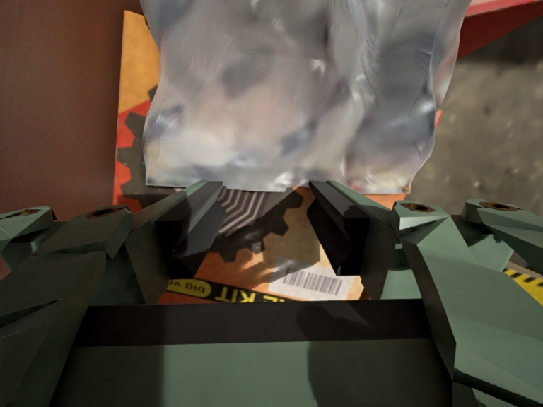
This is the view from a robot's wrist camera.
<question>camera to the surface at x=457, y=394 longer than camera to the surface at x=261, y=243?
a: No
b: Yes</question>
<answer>a: No</answer>
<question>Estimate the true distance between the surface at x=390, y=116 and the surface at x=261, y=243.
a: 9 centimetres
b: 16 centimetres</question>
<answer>a: 9 centimetres</answer>
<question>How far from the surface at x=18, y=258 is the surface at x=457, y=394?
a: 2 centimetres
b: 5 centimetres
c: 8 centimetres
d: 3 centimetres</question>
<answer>c: 8 centimetres</answer>
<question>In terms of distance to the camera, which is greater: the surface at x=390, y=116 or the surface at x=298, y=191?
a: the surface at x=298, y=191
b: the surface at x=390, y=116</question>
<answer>a: the surface at x=298, y=191</answer>
